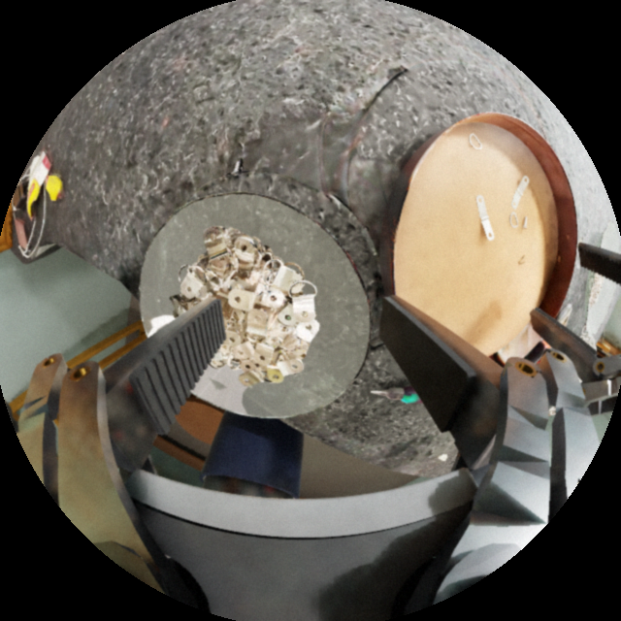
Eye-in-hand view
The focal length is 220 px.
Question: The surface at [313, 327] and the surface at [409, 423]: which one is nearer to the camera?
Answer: the surface at [313, 327]

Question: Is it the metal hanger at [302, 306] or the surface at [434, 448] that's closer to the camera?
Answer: the metal hanger at [302, 306]

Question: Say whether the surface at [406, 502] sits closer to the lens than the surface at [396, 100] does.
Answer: yes

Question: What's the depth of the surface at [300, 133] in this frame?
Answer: 0.113 m

